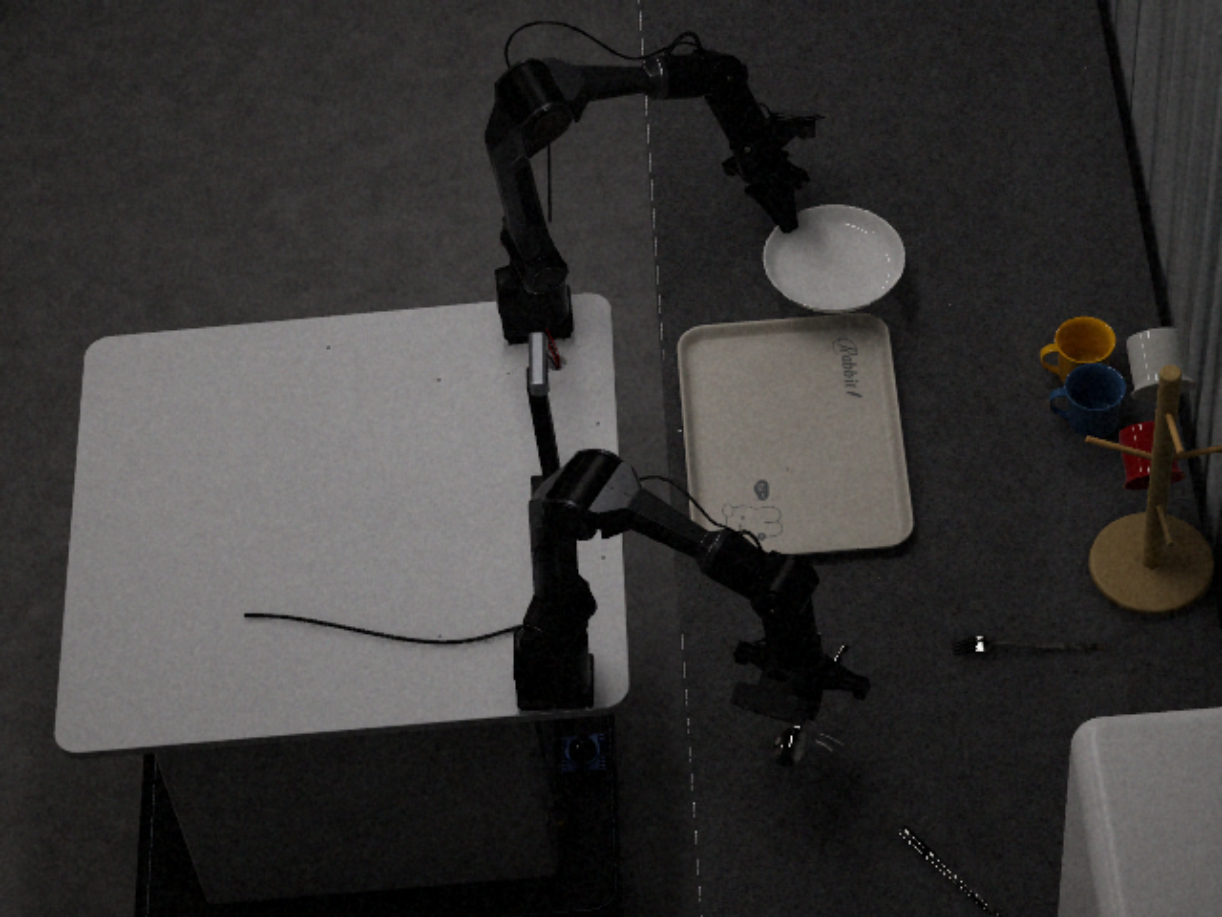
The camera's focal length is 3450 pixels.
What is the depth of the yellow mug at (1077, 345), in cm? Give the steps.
Physical size: about 9.8 cm
Edges: (1041, 362), (1112, 331)
Apparent size = sqrt((1112 - 1041)^2 + (362 - 331)^2) = 77 px
Distance from the camera = focal length * physical size / apparent size = 3450 * 9.8 / 77 = 439.1 cm
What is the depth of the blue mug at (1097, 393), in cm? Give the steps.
Physical size: about 9.2 cm
Edges: (1069, 425), (1118, 371)
Apparent size = sqrt((1118 - 1069)^2 + (425 - 371)^2) = 73 px
Distance from the camera = focal length * physical size / apparent size = 3450 * 9.2 / 73 = 434.8 cm
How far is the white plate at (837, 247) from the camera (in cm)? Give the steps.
Physical size: about 18.2 cm
Edges: (763, 258), (904, 258)
Apparent size = 904 - 763 = 141 px
Distance from the camera = focal length * physical size / apparent size = 3450 * 18.2 / 141 = 445.3 cm
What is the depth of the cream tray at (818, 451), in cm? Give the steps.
Physical size: about 27.2 cm
Edges: (685, 445), (900, 428)
Apparent size = sqrt((900 - 685)^2 + (445 - 428)^2) = 216 px
Distance from the camera = focal length * physical size / apparent size = 3450 * 27.2 / 216 = 434.4 cm
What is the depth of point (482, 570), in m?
4.388
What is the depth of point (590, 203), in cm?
580.0
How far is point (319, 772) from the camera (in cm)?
456.8
